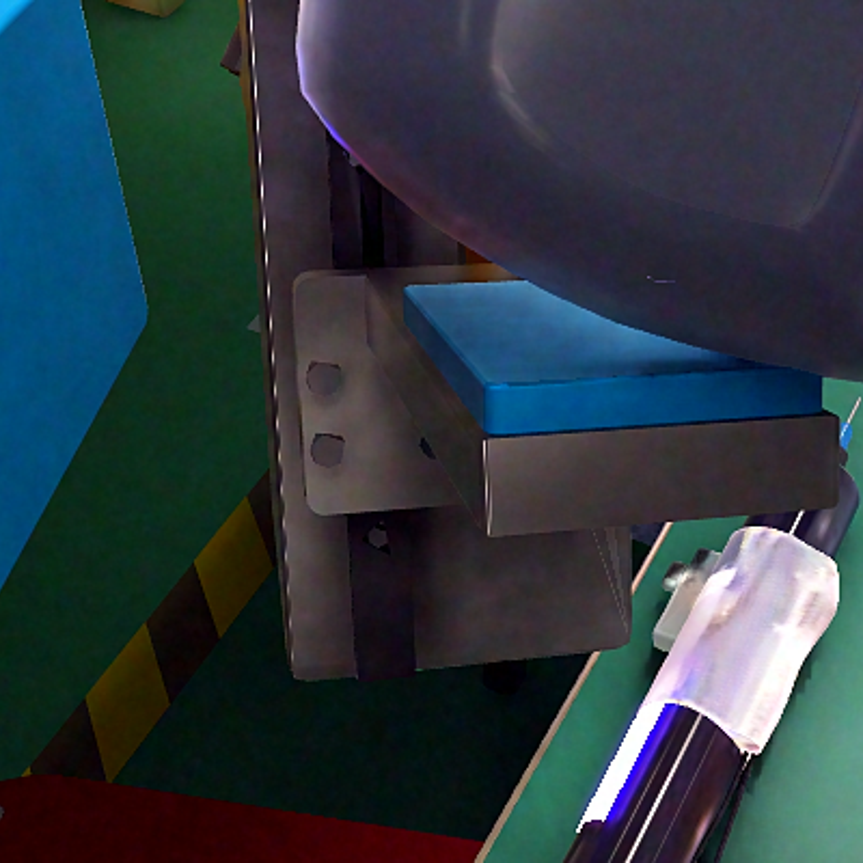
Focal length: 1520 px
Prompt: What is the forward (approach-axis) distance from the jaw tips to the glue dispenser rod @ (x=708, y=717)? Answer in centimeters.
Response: 17.8 centimeters

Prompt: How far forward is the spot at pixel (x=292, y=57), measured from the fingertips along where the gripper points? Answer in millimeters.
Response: 87 millimeters

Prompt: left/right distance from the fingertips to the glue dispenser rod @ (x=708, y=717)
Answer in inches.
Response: right 0.5 inches

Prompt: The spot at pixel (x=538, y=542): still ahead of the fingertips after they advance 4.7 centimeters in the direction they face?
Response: yep

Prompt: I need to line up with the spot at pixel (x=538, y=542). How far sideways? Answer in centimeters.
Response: left 1.6 centimeters

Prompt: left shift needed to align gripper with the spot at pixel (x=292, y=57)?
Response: yep

